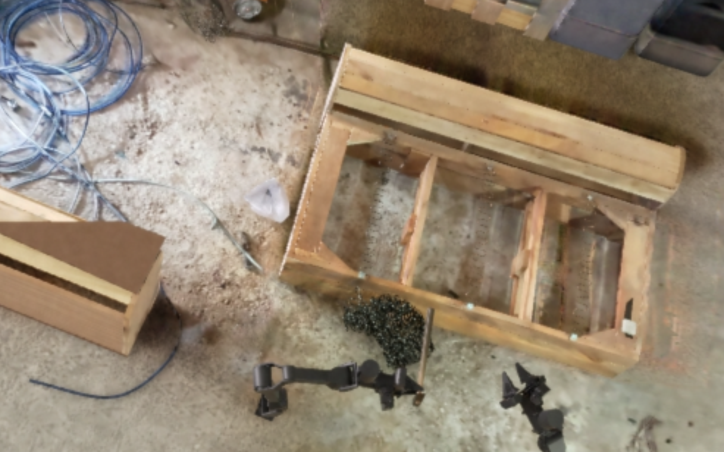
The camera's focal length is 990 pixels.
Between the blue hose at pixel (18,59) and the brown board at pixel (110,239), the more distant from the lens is the blue hose.
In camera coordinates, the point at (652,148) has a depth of 3.62 m.
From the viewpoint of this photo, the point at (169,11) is 3.91 m away.
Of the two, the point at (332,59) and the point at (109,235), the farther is the point at (332,59).
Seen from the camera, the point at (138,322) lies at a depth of 3.20 m.
